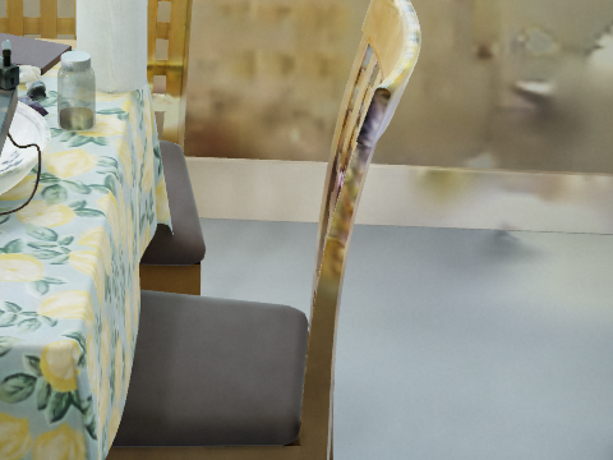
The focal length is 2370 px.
Q: The small glass jar seen at column 74, row 99 from pixel column 335, row 251, distance?
A: 44 centimetres.
Q: How far away from the viewer does pixel column 243, row 449 sit?
A: 321 centimetres.
Q: Would pixel column 171, row 93 be more than 600 centimetres from the camera in this shot? True or false?
A: False.
